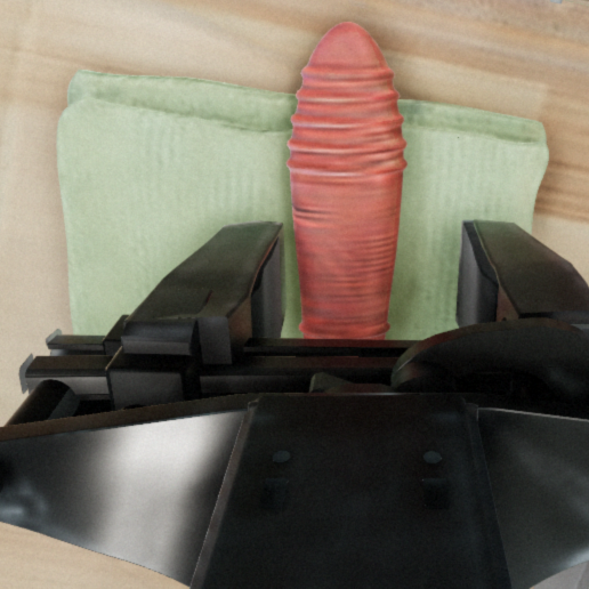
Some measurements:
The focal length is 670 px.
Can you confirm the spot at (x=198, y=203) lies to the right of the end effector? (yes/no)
No.
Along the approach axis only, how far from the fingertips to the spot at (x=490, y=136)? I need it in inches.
0.5in.
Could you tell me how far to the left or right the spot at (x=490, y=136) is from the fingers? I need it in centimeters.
2.7cm right.
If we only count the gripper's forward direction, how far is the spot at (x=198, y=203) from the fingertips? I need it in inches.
0.3in.
